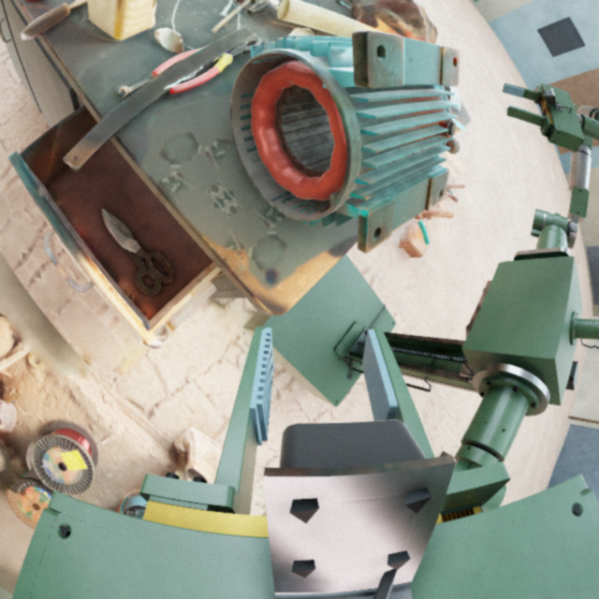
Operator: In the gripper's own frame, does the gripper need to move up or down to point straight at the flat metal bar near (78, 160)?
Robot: up
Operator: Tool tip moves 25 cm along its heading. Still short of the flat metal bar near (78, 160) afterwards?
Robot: nope
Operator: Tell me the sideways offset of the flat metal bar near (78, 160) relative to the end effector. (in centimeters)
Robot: left by 25.6 cm
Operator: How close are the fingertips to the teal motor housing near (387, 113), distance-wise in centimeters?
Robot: 18.8 cm
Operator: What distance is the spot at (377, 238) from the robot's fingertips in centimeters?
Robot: 17.5 cm
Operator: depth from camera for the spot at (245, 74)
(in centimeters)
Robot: 25.0 cm
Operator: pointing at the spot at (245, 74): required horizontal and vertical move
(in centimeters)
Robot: left by 6.4 cm; up by 16.2 cm
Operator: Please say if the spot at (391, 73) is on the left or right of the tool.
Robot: right
